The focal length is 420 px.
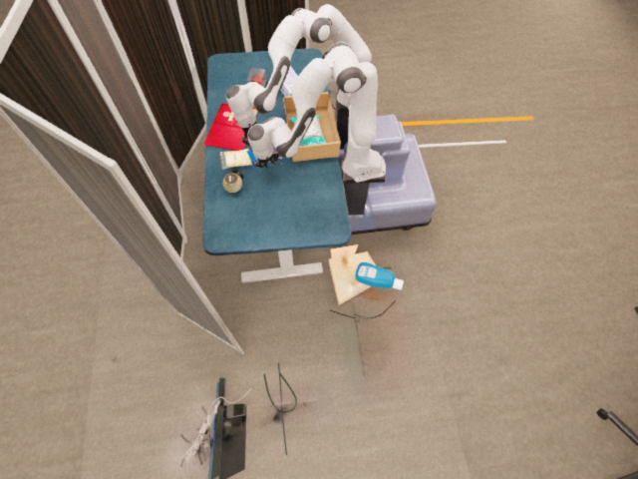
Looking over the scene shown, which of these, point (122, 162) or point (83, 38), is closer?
point (83, 38)

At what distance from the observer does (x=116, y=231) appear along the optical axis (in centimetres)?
162.7

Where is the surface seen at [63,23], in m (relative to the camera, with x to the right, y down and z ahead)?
(-0.880, -0.743, 1.459)

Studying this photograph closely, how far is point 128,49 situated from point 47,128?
4.645ft

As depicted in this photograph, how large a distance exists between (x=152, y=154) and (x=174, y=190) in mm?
467

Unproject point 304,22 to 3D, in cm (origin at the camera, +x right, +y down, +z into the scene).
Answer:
(-6.3, -95.0, 185.7)

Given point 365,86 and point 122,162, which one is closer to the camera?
point 365,86

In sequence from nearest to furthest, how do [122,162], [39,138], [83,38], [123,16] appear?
[39,138], [83,38], [122,162], [123,16]

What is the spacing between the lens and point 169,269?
164.1 cm

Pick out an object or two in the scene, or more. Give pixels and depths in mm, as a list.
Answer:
- pale yellow bag [235,160]: 2211 mm
- blue bottle [373,274]: 2582 mm

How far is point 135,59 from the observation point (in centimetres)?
226.5

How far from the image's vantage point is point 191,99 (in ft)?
9.680

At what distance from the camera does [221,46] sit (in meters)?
3.002

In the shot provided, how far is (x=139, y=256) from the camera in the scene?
1.800 m

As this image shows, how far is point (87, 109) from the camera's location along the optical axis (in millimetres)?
1612

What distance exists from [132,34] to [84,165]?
55.86 inches

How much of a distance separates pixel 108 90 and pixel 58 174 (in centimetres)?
60.1

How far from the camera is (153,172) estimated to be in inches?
91.20
